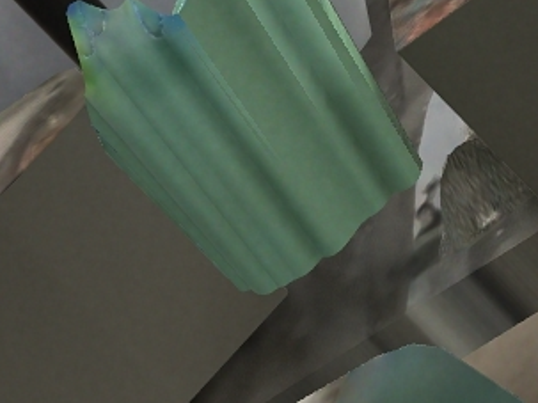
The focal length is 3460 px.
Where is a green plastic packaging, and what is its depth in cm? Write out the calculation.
Pixel: (267, 82)
Edge pixels: (128, 173), (354, 43)
Apparent size = √((354 - 128)² + (173 - 43)²) = 261 px
True size ≈ 8.9 cm
Depth = focal length × true size / apparent size = 3460 × 8.9 / 261 = 118.0 cm
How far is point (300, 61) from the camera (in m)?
1.175
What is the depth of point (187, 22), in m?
1.145
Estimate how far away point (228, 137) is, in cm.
116.1
